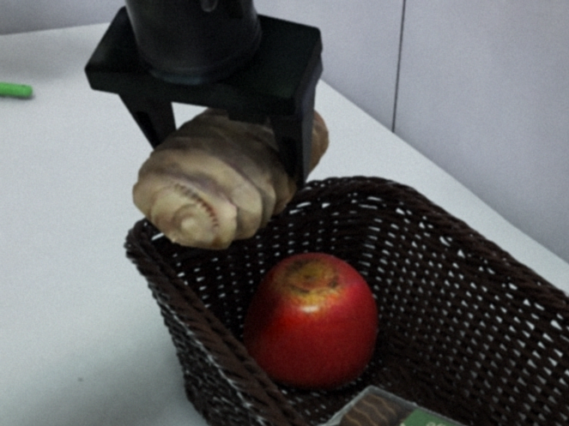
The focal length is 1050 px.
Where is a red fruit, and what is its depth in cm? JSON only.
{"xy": [305, 346], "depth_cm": 59.6}
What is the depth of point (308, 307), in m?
0.593
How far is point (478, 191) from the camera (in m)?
0.886
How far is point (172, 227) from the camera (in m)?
0.520
